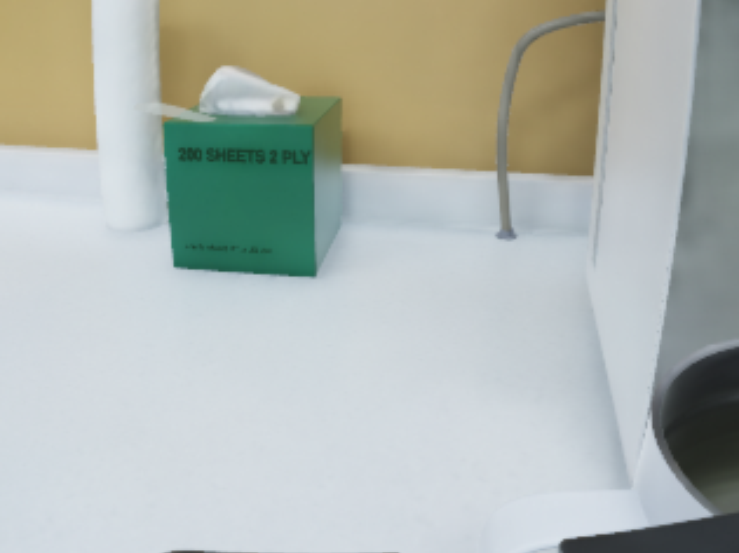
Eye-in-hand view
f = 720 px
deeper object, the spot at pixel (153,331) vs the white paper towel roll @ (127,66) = The white paper towel roll @ (127,66).
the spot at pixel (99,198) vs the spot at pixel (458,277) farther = The spot at pixel (99,198).
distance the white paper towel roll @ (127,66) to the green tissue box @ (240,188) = 16.0 cm.
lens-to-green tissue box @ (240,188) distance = 52.2 cm.
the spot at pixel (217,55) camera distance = 63.6 cm.
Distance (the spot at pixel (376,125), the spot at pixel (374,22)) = 9.2 cm.
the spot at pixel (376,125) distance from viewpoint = 63.4 cm.
